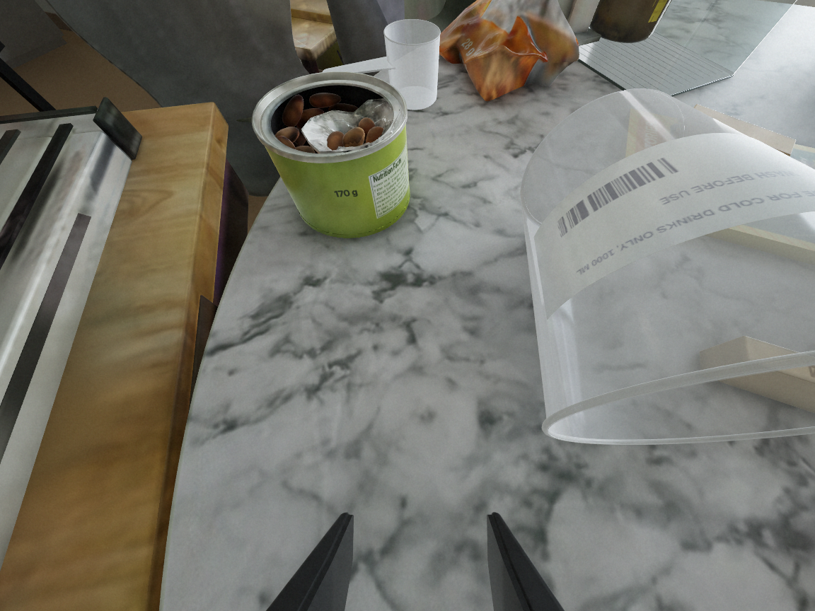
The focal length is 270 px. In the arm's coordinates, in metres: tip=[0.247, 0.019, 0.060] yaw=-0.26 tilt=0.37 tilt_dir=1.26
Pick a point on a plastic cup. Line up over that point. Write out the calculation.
Plastic cup: pixel (634, 269)
Where the gripper would land: (421, 496)
Gap right in the image: about 0.059 m
Gap up in the image: about 0.064 m
Image right, in the arm's axes = (cos(yaw), sin(yaw)) = (cos(-0.26), sin(-0.26)) = (0.966, -0.257)
Image up, in the arm's axes = (-sin(yaw), cos(yaw)) = (0.257, 0.966)
Move = gap right * image right + gap up * image up = 0.059 * (0.966, -0.257) + 0.064 * (0.257, 0.966) = (0.073, 0.047) m
New position = tip + move = (0.247, 0.019) + (0.073, 0.047) = (0.320, 0.066) m
Distance to move = sqrt(0.073^2 + 0.047^2) = 0.087 m
Lined up already (within 0.02 m)? 0.087 >= 0.02, so no
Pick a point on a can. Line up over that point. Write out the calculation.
Can: pixel (366, 203)
Where the gripper would land: (421, 496)
Gap right in the image: about -0.036 m
Gap up in the image: about 0.154 m
Image right, in the arm's axes = (cos(yaw), sin(yaw)) = (cos(-0.26), sin(-0.26)) = (0.966, -0.257)
Image up, in the arm's axes = (-sin(yaw), cos(yaw)) = (0.257, 0.966)
Move = gap right * image right + gap up * image up = -0.036 * (0.966, -0.257) + 0.154 * (0.257, 0.966) = (0.005, 0.158) m
New position = tip + move = (0.247, 0.019) + (0.005, 0.158) = (0.252, 0.177) m
Distance to move = sqrt(0.005^2 + 0.158^2) = 0.158 m
Lined up already (within 0.02 m)? 0.158 >= 0.02, so no
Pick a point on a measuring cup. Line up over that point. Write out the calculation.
Measuring cup: pixel (422, 51)
Where the gripper would land: (421, 496)
Gap right in the image: about -0.002 m
Gap up in the image: about 0.308 m
Image right, in the arm's axes = (cos(yaw), sin(yaw)) = (cos(-0.26), sin(-0.26)) = (0.966, -0.257)
Image up, in the arm's axes = (-sin(yaw), cos(yaw)) = (0.257, 0.966)
Move = gap right * image right + gap up * image up = -0.002 * (0.966, -0.257) + 0.308 * (0.257, 0.966) = (0.077, 0.298) m
New position = tip + move = (0.247, 0.019) + (0.077, 0.298) = (0.324, 0.317) m
Distance to move = sqrt(0.077^2 + 0.298^2) = 0.308 m
Lined up already (within 0.02 m)? 0.308 >= 0.02, so no
